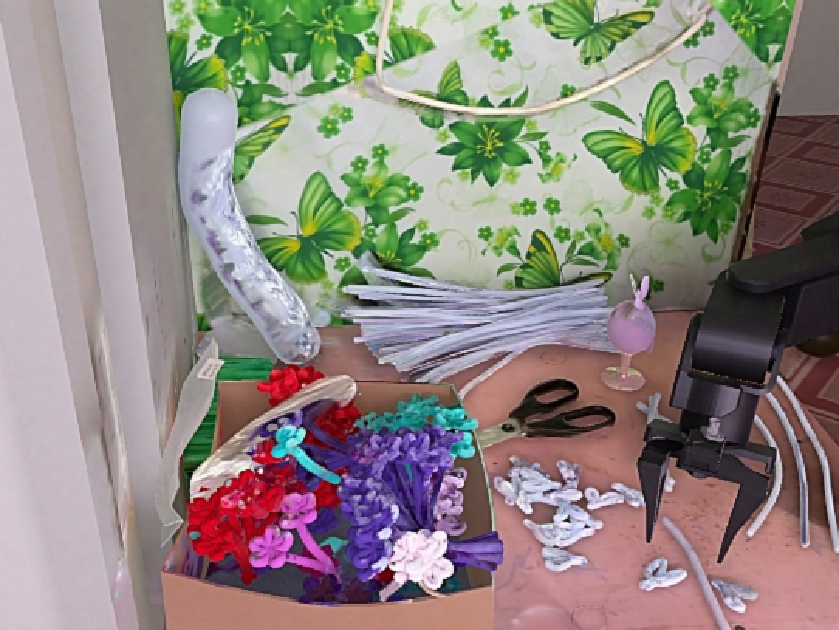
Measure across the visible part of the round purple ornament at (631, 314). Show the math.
True size ≈ 8.8 cm
Edge pixels: (631, 275), (631, 354)
Size in the image = 354 − 275 = 79 px
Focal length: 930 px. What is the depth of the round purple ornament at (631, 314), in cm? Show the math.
Depth = focal length × true size / size in the image = 930 × 8.8 / 79 = 103.6 cm
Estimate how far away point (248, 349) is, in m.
1.130
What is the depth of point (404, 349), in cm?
108.5
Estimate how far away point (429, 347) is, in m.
1.070
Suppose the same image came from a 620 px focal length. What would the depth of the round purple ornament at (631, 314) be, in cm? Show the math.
Depth = focal length × true size / size in the image = 620 × 8.8 / 79 = 69.1 cm
